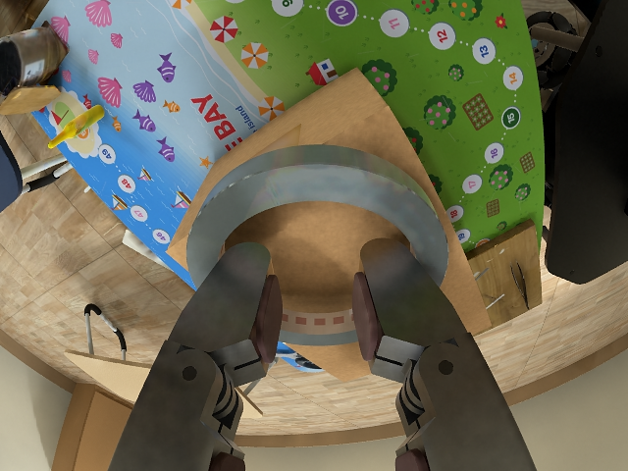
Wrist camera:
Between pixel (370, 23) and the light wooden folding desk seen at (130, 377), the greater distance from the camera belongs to the light wooden folding desk seen at (130, 377).
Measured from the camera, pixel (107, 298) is 872 mm away.
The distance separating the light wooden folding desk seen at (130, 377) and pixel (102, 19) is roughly 866 mm.
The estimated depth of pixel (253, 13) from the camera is 154 mm.
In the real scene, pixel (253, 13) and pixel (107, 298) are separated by 1069 mm, point to point.
